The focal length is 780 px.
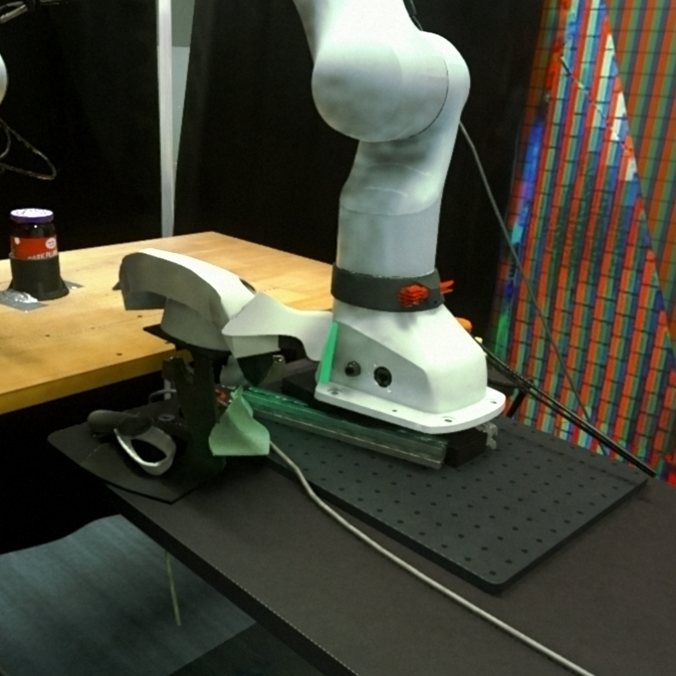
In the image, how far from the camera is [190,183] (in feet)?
6.357

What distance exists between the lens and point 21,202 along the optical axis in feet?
5.803

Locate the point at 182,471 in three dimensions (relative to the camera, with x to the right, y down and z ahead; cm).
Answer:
(-16.2, 13.9, 80.1)

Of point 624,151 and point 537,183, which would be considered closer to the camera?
point 624,151

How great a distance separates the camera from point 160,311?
1.265 m

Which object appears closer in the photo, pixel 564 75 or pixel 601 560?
pixel 601 560

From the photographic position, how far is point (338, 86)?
72.8 centimetres

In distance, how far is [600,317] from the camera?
155.1cm

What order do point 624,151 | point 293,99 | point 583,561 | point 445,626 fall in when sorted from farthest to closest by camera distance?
point 293,99, point 624,151, point 583,561, point 445,626

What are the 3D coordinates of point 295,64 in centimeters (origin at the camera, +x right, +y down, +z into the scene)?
(-9.2, -59.0, 170.9)

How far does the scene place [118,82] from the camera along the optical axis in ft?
6.079

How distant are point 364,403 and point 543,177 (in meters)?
0.896

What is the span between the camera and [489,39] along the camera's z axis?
149.7cm

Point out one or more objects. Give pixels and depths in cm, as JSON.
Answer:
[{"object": "black taped holder", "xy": [35, 282], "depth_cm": 127.3}, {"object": "dark jar", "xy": [23, 243], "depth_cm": 125.4}, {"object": "curved white shell", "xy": [234, 306], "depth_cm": 70.7}]

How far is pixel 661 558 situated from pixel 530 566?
0.445 ft

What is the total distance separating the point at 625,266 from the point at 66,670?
1415 millimetres

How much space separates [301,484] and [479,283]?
92.7 cm

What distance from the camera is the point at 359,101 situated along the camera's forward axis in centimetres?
72.6
